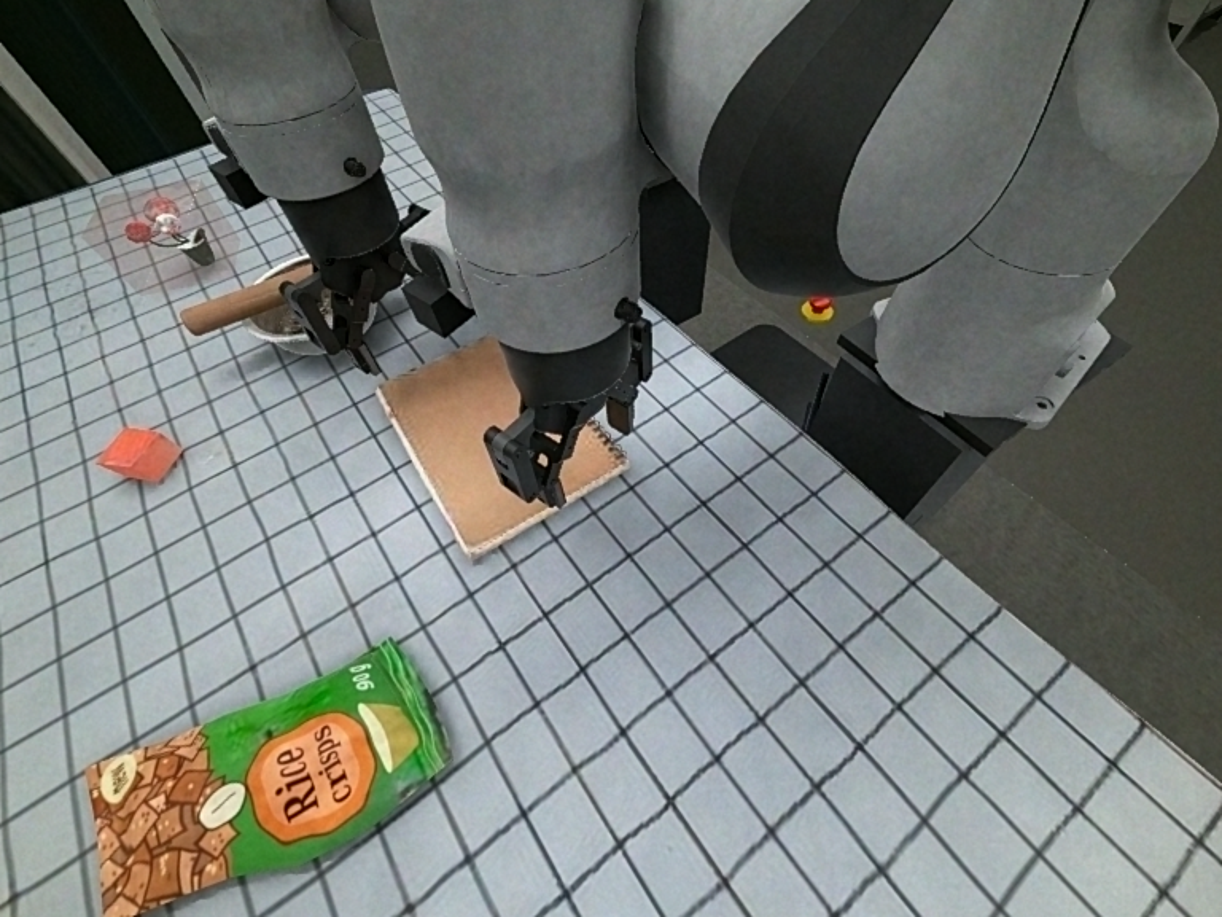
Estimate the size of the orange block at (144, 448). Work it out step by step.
Real size ~ 4.9 cm
Edges: (124, 475), (157, 431)
Size in pixels = sqrt((157 - 124)**2 + (475 - 431)**2) = 55 px
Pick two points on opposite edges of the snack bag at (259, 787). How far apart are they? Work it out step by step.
Real size ~ 10.5 cm
Edges: (227, 713), (293, 865)
Size in pixels = sqrt((293 - 227)**2 + (865 - 713)**2) = 166 px
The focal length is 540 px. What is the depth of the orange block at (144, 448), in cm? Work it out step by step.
Depth = focal length * real size / size in pixels = 540 * 4.9 / 55 = 48.1 cm
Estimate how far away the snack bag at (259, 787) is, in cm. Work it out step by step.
Depth = focal length * real size / size in pixels = 540 * 10.5 / 166 = 34.2 cm
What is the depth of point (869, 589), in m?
0.402
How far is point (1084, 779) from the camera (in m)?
0.330
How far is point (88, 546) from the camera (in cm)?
45.8
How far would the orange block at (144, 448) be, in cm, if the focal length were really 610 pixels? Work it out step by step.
Depth = focal length * real size / size in pixels = 610 * 4.9 / 55 = 54.3 cm
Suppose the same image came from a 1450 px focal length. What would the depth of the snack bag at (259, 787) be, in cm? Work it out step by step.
Depth = focal length * real size / size in pixels = 1450 * 10.5 / 166 = 91.7 cm
